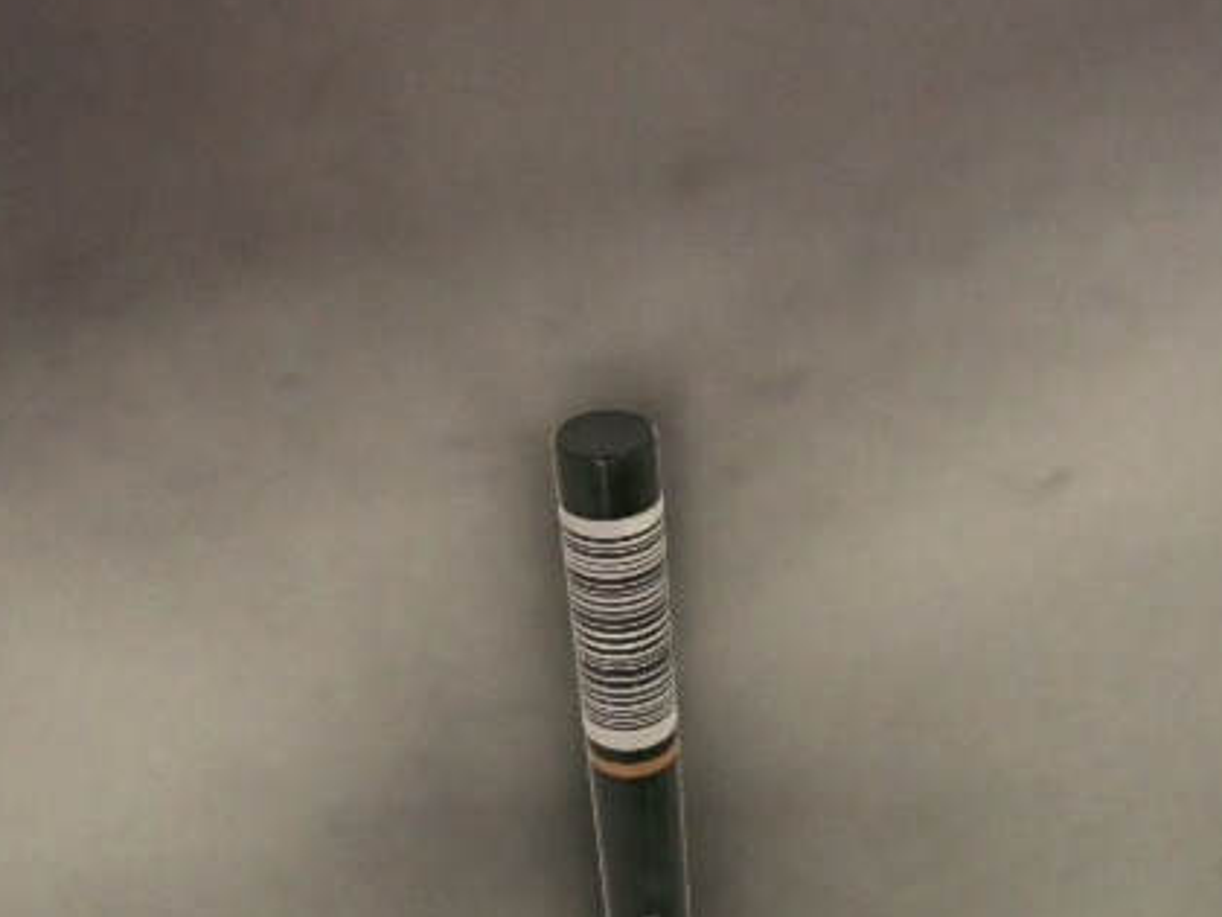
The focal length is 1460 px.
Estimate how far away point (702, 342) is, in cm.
14.7
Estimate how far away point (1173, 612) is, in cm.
16.9
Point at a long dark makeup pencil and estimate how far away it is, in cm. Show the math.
Location: (629, 796)
Edges: (596, 838), (683, 832)
Span in pixels = √((683 − 596)² + (838 − 832)²) = 87 px
Physical span ≈ 1.0 cm
Distance = focal length × physical span ÷ span in pixels = 1460 × 1.0 ÷ 87 = 16.8 cm
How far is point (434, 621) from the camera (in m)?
0.17
